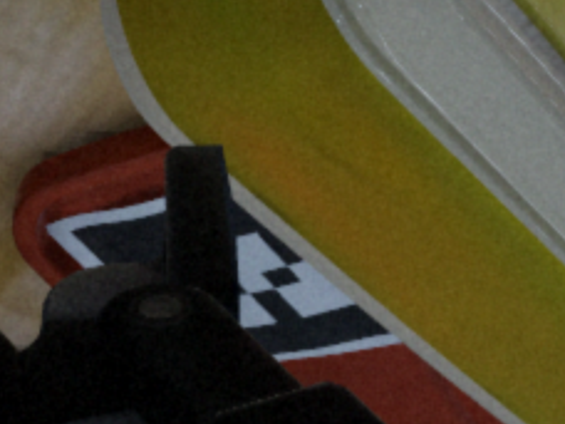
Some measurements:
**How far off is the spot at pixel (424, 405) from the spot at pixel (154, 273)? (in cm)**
35.0

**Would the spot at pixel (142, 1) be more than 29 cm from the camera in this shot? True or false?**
False

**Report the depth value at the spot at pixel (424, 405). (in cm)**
47.5

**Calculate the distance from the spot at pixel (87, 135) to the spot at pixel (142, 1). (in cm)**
17.3

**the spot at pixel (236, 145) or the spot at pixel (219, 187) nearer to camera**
spot at pixel (219, 187)

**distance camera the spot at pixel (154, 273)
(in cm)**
13.7

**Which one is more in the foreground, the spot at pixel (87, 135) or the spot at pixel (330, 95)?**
spot at pixel (330, 95)

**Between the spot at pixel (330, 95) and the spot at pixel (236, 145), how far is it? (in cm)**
2.4

